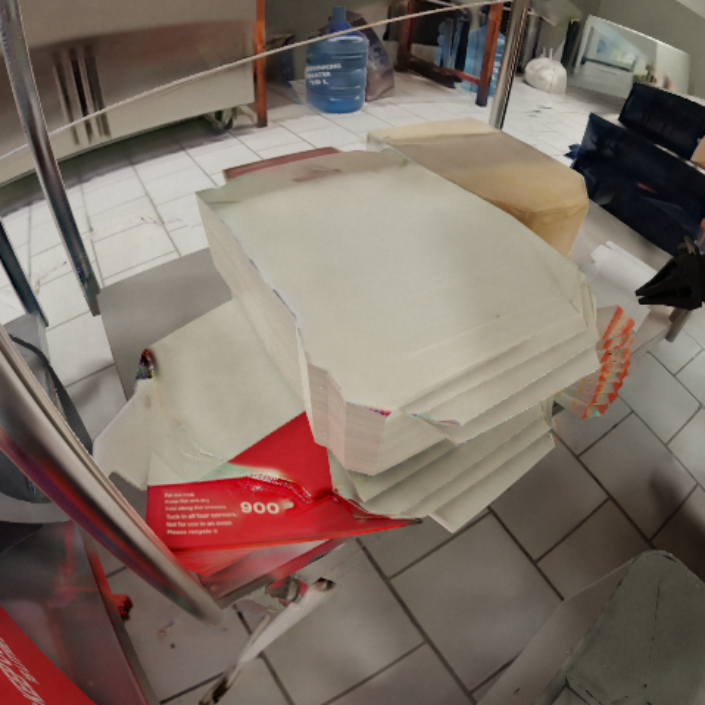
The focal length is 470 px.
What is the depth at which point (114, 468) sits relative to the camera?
0.390 metres

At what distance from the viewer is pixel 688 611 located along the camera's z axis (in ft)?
1.119

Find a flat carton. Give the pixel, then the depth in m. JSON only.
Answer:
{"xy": [175, 414], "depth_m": 0.436}

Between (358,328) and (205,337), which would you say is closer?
(358,328)

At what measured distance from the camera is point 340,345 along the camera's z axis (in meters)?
0.337

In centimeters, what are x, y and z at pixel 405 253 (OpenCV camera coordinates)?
(4.8, -9.1, 42.0)

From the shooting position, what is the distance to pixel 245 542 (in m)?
0.364

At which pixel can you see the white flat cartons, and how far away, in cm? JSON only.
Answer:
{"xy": [392, 250], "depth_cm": 42.2}

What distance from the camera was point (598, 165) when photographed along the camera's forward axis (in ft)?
3.365

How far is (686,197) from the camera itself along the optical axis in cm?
84.5

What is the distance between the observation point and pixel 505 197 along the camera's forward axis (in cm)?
66.1

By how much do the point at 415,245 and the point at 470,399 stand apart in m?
0.174

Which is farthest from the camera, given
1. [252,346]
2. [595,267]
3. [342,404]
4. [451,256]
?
[595,267]

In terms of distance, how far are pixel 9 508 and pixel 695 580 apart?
744mm

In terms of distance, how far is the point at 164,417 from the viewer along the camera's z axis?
43.1 cm

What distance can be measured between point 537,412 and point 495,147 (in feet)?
1.838

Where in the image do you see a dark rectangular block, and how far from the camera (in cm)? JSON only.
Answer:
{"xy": [636, 146], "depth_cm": 88.2}

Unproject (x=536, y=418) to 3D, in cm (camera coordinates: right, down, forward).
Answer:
(19.6, 6.7, 46.7)

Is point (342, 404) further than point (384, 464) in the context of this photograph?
No

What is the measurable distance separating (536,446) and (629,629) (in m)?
0.224
